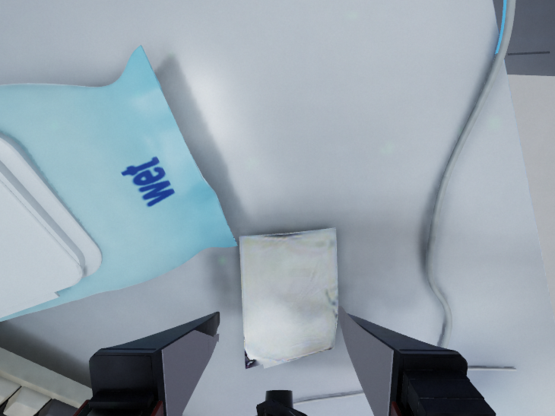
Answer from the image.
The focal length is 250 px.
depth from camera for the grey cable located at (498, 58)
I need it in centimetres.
Around 13.3 cm.
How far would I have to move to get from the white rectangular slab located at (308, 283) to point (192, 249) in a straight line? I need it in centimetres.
Estimated: 8.6 cm.
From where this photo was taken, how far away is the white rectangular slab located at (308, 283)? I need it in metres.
Around 0.184 m.
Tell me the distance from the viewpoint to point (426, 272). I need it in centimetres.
It's about 18.8 cm away.
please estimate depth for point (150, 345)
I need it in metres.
Looks like 0.113 m.
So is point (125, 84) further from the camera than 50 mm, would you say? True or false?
True.
